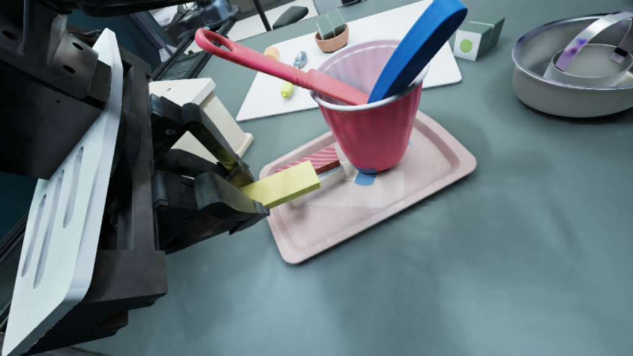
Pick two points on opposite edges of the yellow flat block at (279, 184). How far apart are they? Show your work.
True size ~ 2.6 cm
Endpoints: (275, 174), (286, 202)
Apparent size = sqrt((286 - 275)**2 + (202 - 174)**2) = 30 px
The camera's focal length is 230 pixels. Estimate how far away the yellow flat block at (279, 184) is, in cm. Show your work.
Depth = focal length * true size / apparent size = 230 * 2.6 / 30 = 19.9 cm
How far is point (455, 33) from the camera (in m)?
0.370
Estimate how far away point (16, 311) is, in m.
0.067
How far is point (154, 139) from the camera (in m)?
0.135
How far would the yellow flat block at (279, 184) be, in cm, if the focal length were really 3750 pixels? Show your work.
Depth = focal length * true size / apparent size = 3750 * 2.6 / 30 = 325.0 cm
